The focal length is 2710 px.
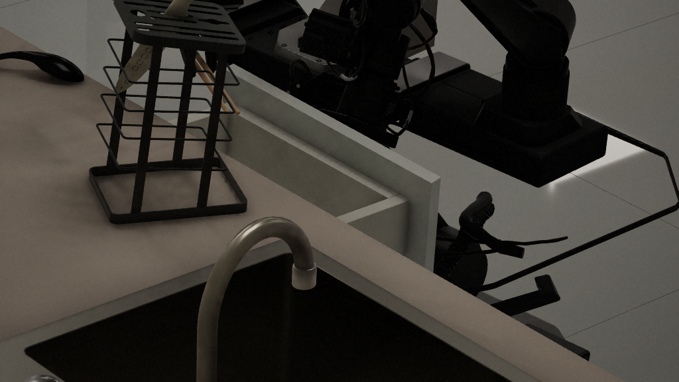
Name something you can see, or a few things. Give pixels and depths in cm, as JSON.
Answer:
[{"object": "dark gray rack", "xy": [136, 217], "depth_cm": 289.3}, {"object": "faucet", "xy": [207, 372], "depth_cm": 233.3}, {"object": "black spoon", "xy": [61, 70], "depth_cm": 319.2}]

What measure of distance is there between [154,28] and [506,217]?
6.387 ft

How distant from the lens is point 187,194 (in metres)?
2.96

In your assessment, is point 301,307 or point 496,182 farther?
point 496,182

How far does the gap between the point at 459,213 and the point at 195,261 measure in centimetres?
190.6

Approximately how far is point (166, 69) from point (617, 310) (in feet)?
5.39

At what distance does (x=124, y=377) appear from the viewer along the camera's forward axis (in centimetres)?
275.8

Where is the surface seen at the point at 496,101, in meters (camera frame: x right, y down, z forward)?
(0.190, -0.109, 3.284)

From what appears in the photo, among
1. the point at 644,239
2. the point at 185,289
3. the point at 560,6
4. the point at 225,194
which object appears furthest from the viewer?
the point at 644,239

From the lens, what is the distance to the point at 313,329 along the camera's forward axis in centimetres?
286.3

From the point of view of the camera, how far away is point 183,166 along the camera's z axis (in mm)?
3015

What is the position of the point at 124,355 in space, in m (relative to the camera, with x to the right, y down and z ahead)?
(-0.217, 0.167, 2.746)

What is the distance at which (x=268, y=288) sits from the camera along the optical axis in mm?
2856

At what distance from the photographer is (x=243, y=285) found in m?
2.83

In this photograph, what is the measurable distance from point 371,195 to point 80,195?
1.220 feet

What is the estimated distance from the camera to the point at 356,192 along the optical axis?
3.16 metres

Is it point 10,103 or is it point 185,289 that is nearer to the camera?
point 185,289

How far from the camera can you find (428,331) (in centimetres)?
272.2
